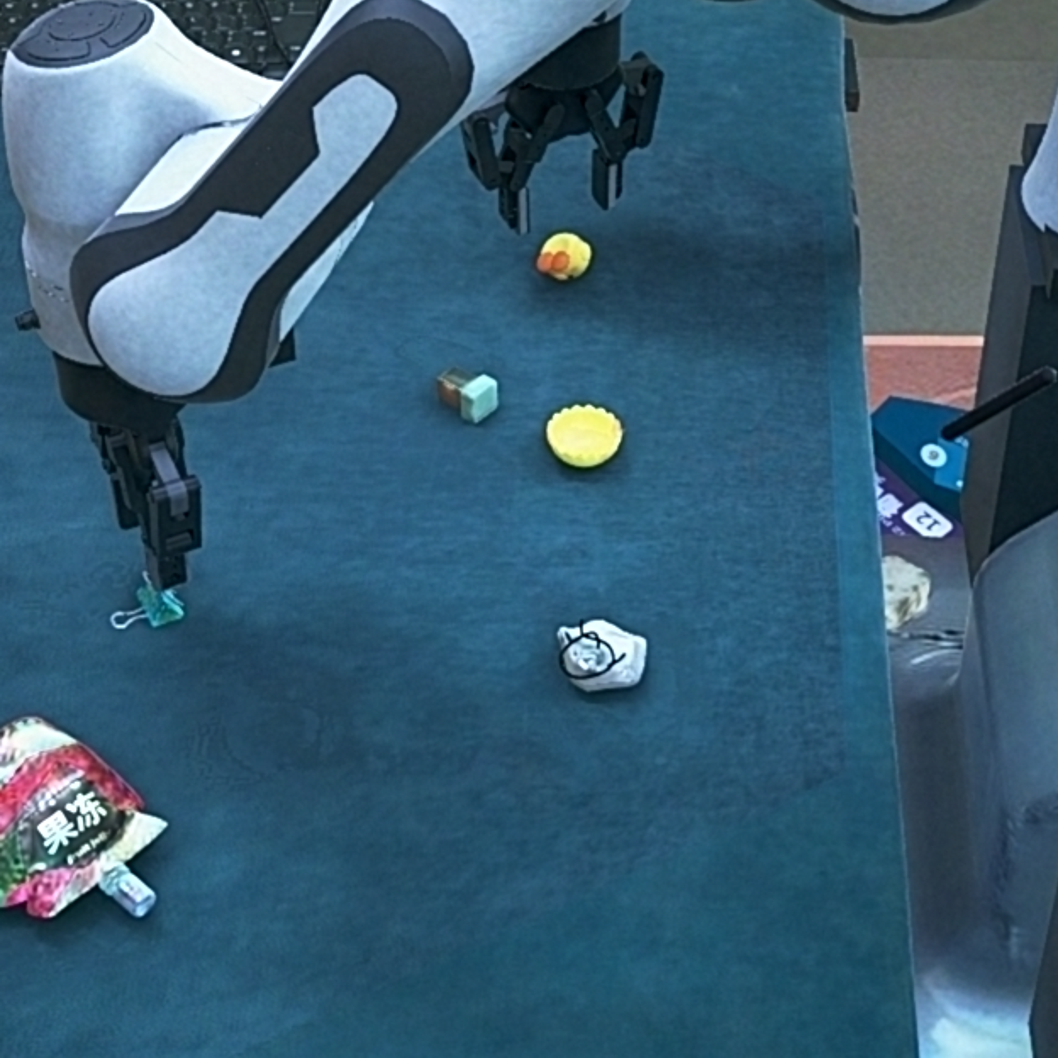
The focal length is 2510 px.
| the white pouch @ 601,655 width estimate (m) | 0.05 |
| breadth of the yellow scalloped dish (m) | 0.04 |
